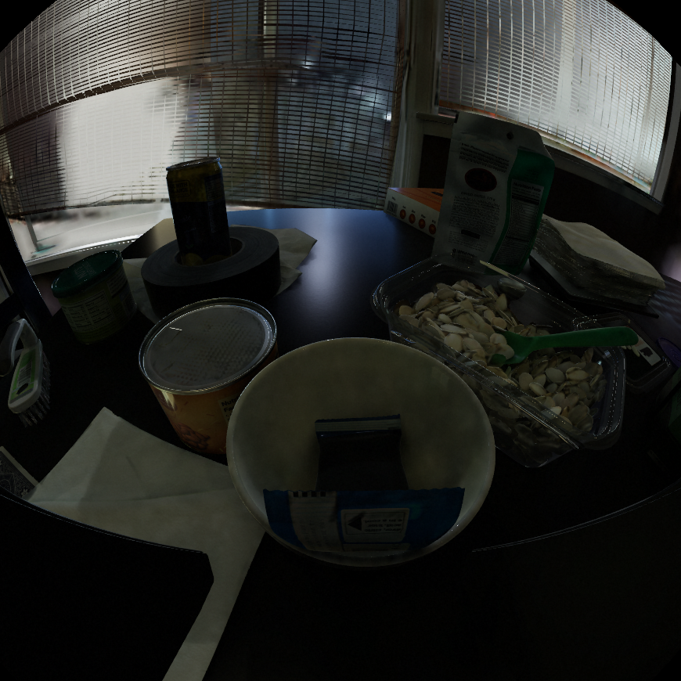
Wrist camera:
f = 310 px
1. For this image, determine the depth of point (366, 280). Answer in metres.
0.356 m
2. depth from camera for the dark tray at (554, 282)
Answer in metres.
0.322 m
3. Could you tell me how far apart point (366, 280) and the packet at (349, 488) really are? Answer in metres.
0.269 m
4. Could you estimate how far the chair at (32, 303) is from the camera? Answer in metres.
0.453 m
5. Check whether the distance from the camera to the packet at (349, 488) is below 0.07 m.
no
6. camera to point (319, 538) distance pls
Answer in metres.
0.072 m
